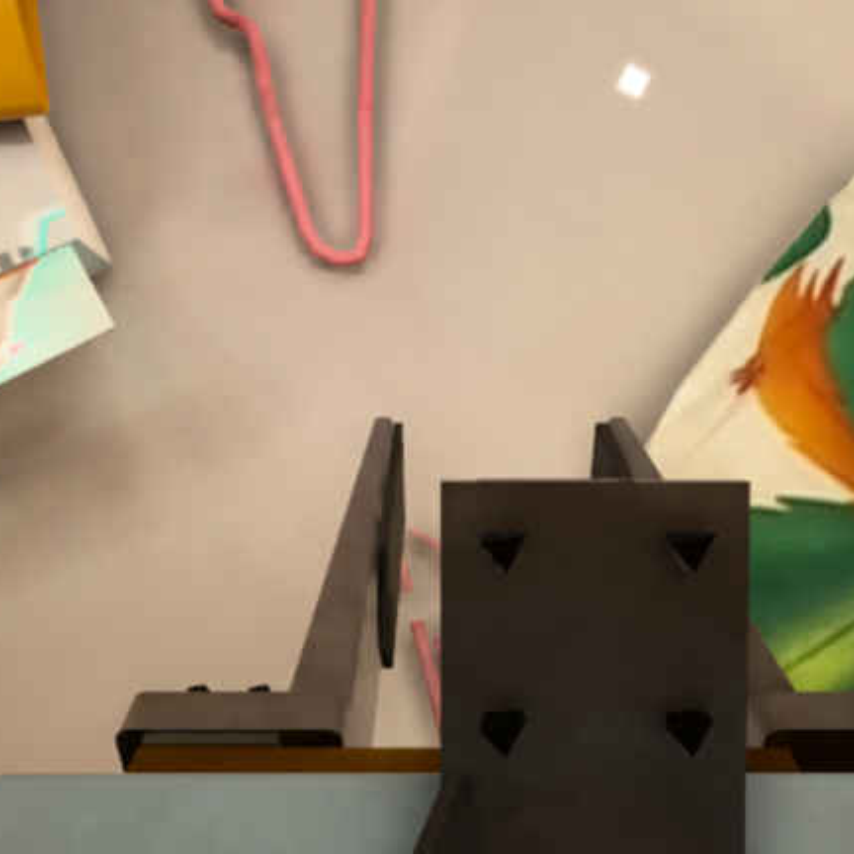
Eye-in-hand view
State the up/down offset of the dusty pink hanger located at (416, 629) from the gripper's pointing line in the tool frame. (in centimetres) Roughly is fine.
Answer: About 7 centimeters down.
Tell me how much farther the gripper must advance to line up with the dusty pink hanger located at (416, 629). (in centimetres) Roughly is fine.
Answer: The dusty pink hanger located at (416, 629) is 3 centimeters ahead.
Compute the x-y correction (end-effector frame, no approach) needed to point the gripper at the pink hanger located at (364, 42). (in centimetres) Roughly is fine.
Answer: Needs 4 centimeters left and 10 centimeters up to point at the pink hanger located at (364, 42).
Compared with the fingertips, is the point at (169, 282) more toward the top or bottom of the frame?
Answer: The point at (169, 282) is nearer the top of the frame than the fingertips.
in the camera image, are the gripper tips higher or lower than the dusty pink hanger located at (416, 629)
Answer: In the camera image, the gripper tips appear higher than the dusty pink hanger located at (416, 629).
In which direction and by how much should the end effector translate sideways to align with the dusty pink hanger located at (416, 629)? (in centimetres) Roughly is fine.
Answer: 2 centimeters left, more or less.
